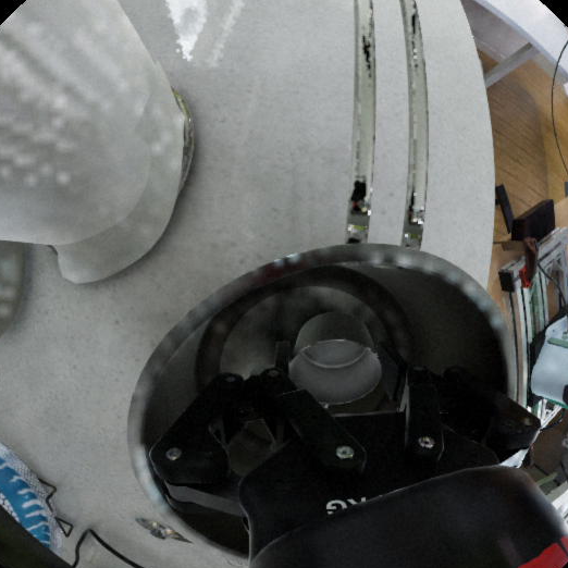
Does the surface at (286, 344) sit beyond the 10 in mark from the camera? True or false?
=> False
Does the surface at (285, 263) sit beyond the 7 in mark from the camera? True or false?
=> False
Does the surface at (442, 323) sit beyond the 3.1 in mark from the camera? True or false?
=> True
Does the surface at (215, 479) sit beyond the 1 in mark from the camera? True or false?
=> True
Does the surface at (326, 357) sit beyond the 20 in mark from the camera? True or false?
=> False
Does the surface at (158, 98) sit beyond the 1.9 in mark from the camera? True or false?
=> True
